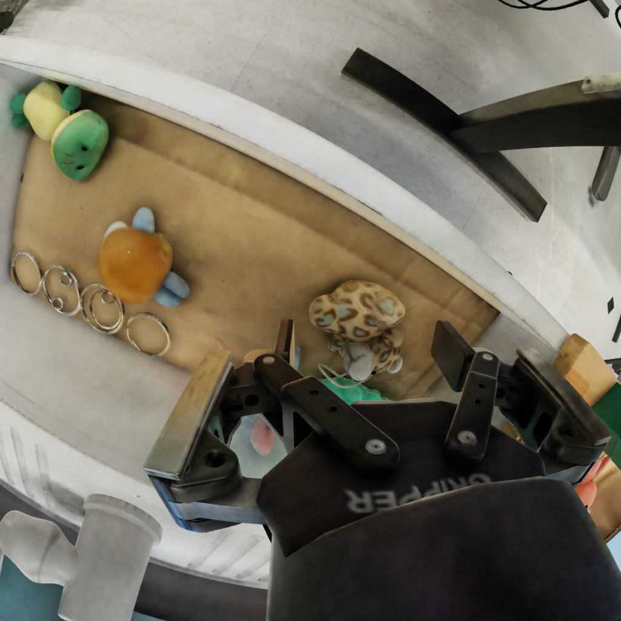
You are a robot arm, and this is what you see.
Is the separation between the metal rings at x=70, y=275 and the camera under 26 centimeters? (Y/N)

Y

Does the leopard print plush toy at x=375, y=308 lie farther from the camera than the spot at pixel x=449, y=388? (Y/N)

N

Give me the direct distance from the leopard print plush toy at x=375, y=308 to the metal rings at x=70, y=275. A rough figure will do.

Estimated: 19 centimeters.

Judging by depth only, is the orange toy at x=120, y=262 nearer to the viewer than the spot at pixel x=435, y=436? (Y/N)

N

Which is further off, the spot at pixel x=532, y=40 or the spot at pixel x=453, y=341?

It's the spot at pixel x=532, y=40.

what depth is the spot at pixel x=113, y=203 at
A rough figure will do.

I'd say 15 centimeters.

